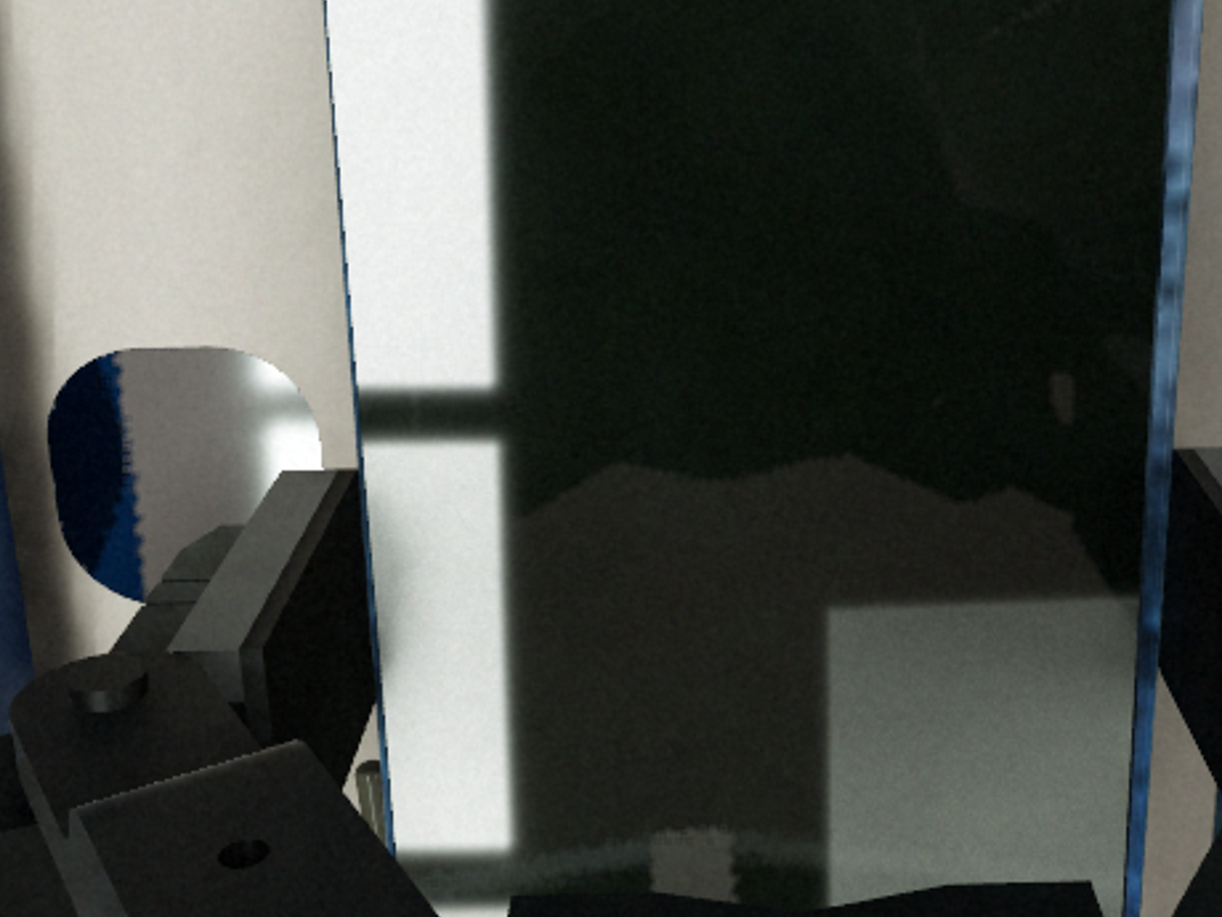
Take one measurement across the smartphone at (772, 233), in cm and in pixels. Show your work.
Real size ~ 7.1 cm
Edges: (340, 233), (1187, 233)
Size in the image = 1187 - 340 = 847 px
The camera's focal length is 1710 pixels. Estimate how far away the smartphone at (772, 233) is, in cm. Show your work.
Distance from the camera = focal length * real size / size in the image = 1710 * 7.1 / 847 = 14.3 cm
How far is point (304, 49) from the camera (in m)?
0.17
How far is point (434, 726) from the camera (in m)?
0.16
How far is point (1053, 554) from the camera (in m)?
0.15
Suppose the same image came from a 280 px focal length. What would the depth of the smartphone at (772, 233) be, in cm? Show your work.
Distance from the camera = focal length * real size / size in the image = 280 * 7.1 / 847 = 2.3 cm
